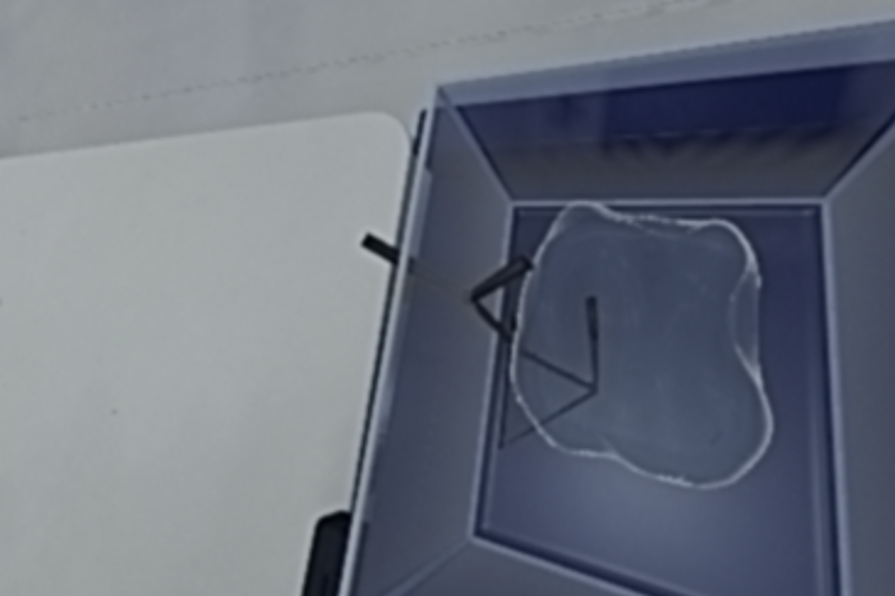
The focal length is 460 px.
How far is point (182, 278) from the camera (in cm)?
38.7
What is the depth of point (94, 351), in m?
0.41
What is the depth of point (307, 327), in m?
0.32
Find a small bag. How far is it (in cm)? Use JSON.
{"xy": [682, 423], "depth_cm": 7.8}
